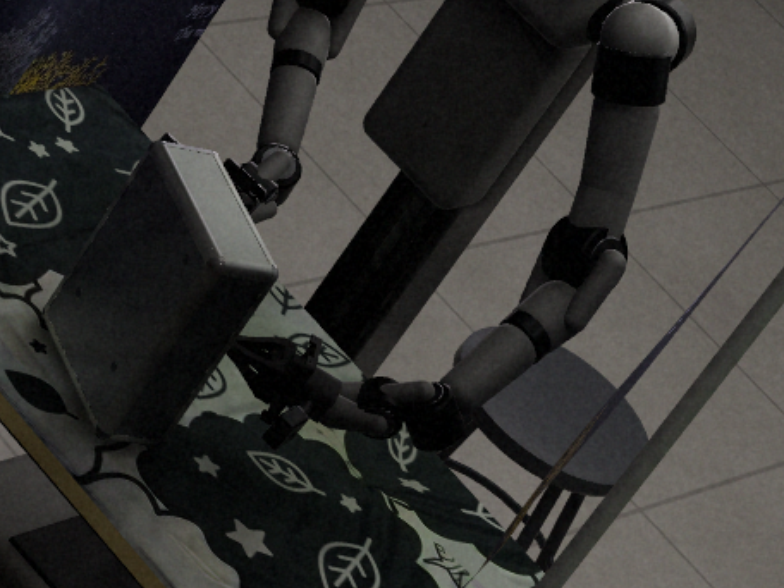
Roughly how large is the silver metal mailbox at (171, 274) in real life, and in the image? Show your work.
Real size: about 30.7 cm
Opposite edges: (84, 406), (232, 184)
Apparent size = sqrt((232 - 84)^2 + (406 - 184)^2) = 267 px
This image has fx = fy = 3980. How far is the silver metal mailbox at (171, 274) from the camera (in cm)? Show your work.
Distance from the camera = focal length * real size / apparent size = 3980 * 30.7 / 267 = 457.6 cm
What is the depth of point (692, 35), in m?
4.730
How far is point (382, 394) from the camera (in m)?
4.553
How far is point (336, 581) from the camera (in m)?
4.569
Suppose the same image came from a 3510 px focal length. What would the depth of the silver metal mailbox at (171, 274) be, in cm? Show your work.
Distance from the camera = focal length * real size / apparent size = 3510 * 30.7 / 267 = 403.6 cm
